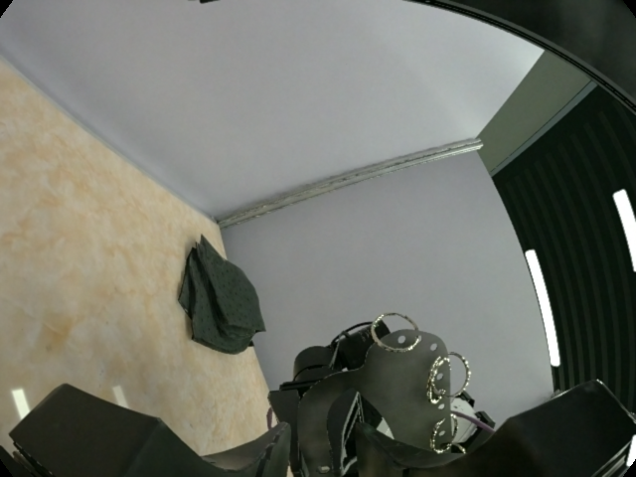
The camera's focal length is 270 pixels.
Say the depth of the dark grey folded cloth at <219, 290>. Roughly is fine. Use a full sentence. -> Seen from the camera, the dark grey folded cloth at <219, 290> lies at a depth of 48 cm.
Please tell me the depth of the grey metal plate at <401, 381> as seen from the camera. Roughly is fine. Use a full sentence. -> The photo places the grey metal plate at <401, 381> at a depth of 11 cm.
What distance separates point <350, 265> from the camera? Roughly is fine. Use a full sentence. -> Measured from the camera, point <350, 265> is 76 cm away.
